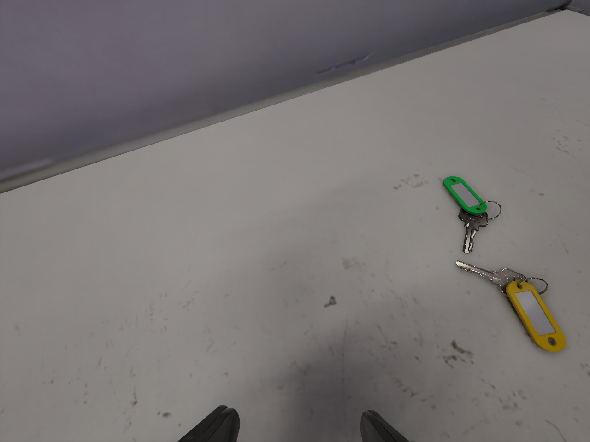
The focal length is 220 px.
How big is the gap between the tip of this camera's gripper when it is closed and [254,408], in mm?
90

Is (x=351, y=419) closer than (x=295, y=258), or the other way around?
(x=351, y=419)

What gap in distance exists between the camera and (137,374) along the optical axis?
0.167 meters

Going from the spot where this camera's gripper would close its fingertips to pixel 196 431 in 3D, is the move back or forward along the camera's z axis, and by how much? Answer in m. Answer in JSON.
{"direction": "back", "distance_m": 0.019}

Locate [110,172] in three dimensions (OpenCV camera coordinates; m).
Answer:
(-0.236, -0.062, 0.278)

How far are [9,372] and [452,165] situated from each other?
45.1cm

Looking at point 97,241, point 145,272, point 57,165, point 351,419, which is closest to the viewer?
point 351,419

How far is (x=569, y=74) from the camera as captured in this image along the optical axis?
0.310 meters

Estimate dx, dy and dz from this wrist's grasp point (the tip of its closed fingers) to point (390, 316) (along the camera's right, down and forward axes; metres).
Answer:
(0.074, 0.002, 0.085)

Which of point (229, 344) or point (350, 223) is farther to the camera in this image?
point (350, 223)

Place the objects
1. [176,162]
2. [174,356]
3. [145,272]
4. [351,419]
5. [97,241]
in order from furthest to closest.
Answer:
[176,162] → [97,241] → [145,272] → [174,356] → [351,419]

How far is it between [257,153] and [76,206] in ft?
0.724

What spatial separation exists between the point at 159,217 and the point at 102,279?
0.076 m

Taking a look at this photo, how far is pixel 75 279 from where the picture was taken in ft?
0.686

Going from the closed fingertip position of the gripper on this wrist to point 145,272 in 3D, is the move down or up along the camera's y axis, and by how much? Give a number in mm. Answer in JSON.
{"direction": "up", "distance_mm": 25}

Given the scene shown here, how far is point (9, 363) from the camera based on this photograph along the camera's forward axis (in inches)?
6.95

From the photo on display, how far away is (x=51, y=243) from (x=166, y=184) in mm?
128

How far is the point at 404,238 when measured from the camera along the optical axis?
205 mm

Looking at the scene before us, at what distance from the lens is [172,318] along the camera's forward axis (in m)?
0.185

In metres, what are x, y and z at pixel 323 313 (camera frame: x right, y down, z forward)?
(0.024, 0.076, 0.178)

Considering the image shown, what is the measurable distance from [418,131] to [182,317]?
0.333 m

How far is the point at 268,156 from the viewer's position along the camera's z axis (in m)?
0.272

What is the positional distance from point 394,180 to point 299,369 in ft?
0.668

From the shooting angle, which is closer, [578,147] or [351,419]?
[351,419]

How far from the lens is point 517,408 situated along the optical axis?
142 mm

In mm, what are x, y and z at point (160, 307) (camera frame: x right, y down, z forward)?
(-118, 76, 190)

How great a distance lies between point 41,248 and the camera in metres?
0.229
